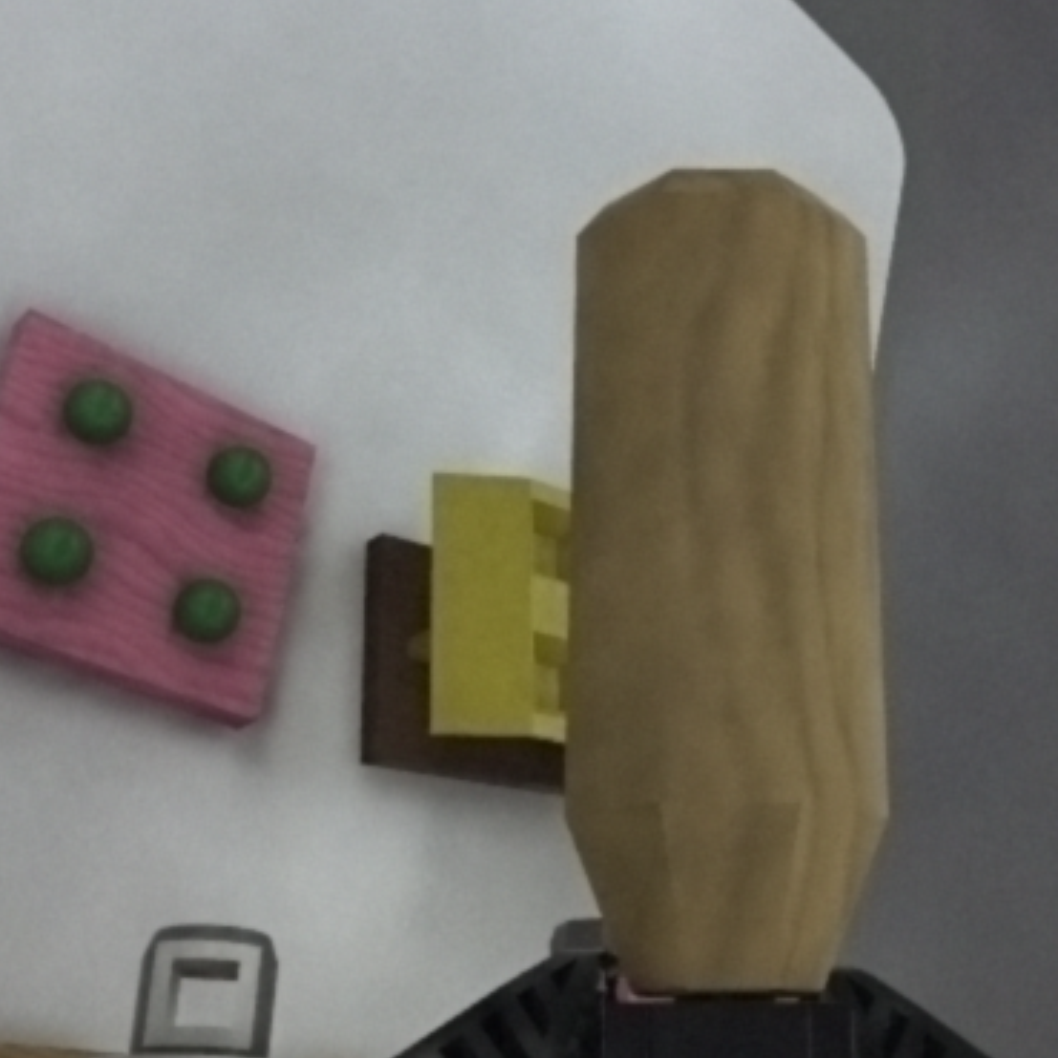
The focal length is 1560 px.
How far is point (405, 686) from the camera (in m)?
0.462
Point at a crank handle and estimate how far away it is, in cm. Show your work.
Pixel: (772, 537)
Edges: (568, 670), (883, 670)
Size in the image = 883 − 568 = 315 px
Real size ≈ 1.9 cm
Depth = focal length × real size ÷ size in the image = 1560 × 1.9 ÷ 315 = 9.4 cm
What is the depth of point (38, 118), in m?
0.443
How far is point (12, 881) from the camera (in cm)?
37.8
